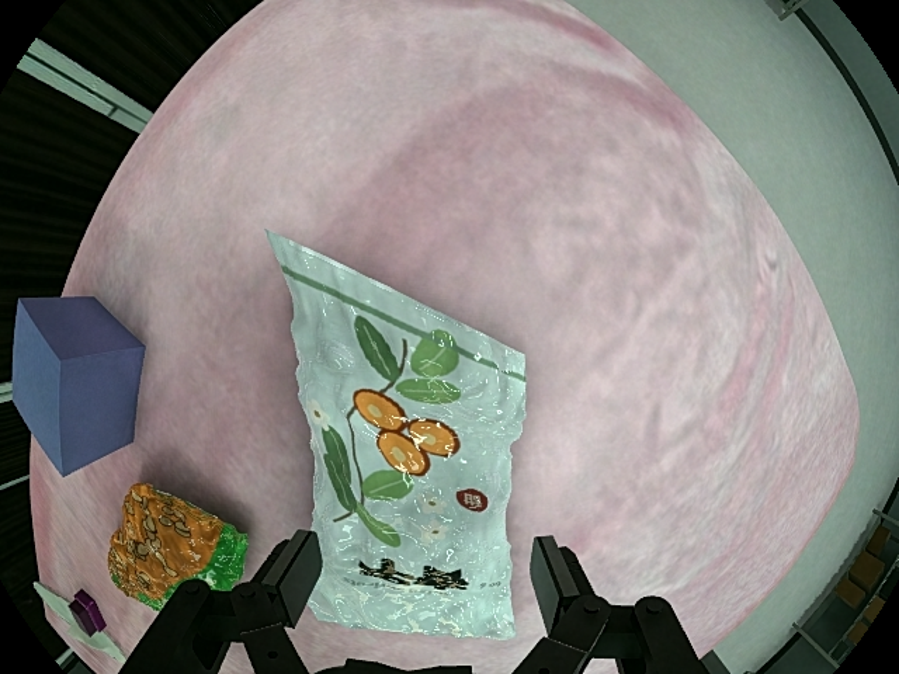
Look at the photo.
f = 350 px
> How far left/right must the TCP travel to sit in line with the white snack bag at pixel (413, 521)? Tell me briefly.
Around 0.005 meters left.
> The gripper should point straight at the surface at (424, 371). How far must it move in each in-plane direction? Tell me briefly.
Jog 0.000 meters right and 0.071 meters up.
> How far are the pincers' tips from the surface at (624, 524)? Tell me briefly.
Something like 0.135 meters.
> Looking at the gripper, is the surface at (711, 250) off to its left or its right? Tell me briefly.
Easy: right.
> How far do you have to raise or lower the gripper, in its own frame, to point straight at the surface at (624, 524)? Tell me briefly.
Move 0.035 meters down.
